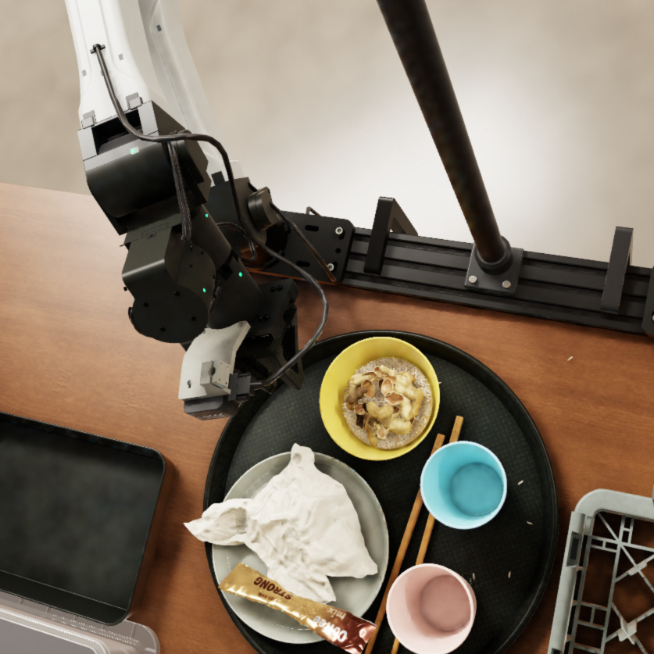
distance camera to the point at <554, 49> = 67.7 inches
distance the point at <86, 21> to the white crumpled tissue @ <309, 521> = 19.1 inches
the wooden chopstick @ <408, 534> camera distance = 33.6 inches
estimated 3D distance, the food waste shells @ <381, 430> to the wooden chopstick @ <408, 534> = 4.1 inches
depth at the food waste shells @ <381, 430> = 33.7 inches
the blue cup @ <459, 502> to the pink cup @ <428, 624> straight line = 4.6 inches
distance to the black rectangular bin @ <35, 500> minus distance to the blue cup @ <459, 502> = 6.1 inches
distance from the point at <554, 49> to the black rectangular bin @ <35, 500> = 50.5 inches
